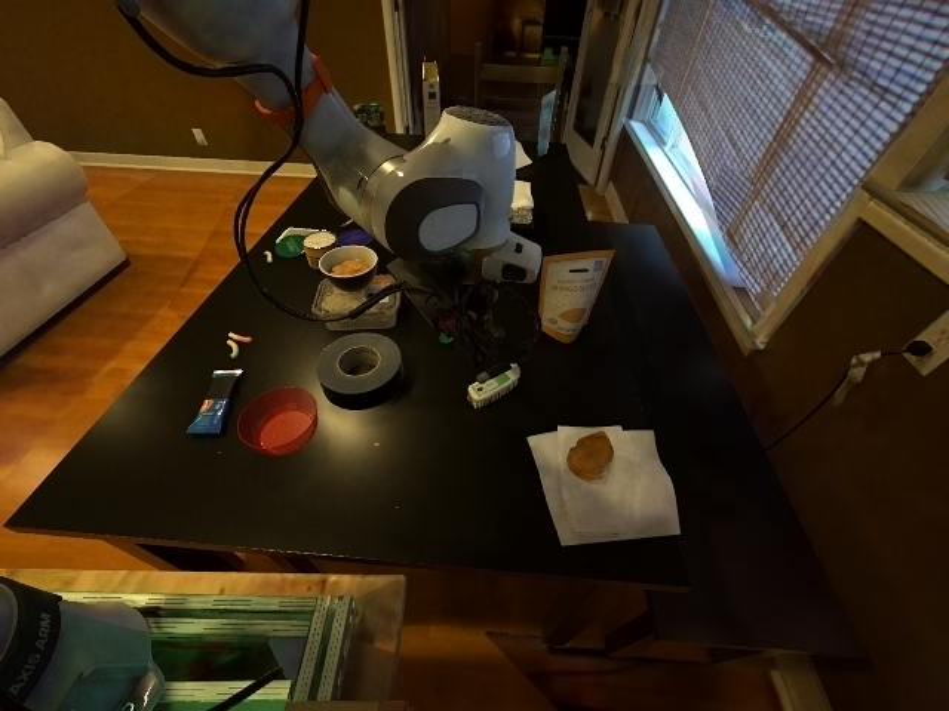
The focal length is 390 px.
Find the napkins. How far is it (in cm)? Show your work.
Pixel: (644, 491)
Opposite edges: (542, 488), (668, 475)
Apparent span = √((668 - 542)² + (488 - 475)²) = 127 px
True span ≈ 20.2 cm
Depth = focal length × true span / apparent span = 390 × 20.2 / 127 = 62.0 cm
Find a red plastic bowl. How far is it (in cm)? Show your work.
Pixel: (275, 418)
Opposite edges: (239, 421), (316, 421)
Apparent span = 316 - 239 = 77 px
True span ≈ 12.8 cm
Depth = focal length × true span / apparent span = 390 × 12.8 / 77 = 64.8 cm
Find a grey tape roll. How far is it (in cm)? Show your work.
Pixel: (341, 382)
Opposite edges: (316, 371), (402, 371)
Apparent span = 402 - 316 = 86 px
True span ≈ 15.3 cm
Depth = focal length × true span / apparent span = 390 × 15.3 / 86 = 69.4 cm
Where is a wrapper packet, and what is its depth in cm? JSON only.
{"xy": [227, 387], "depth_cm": 70.9}
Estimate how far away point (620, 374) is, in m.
0.777
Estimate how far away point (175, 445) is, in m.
0.641
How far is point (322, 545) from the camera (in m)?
0.539
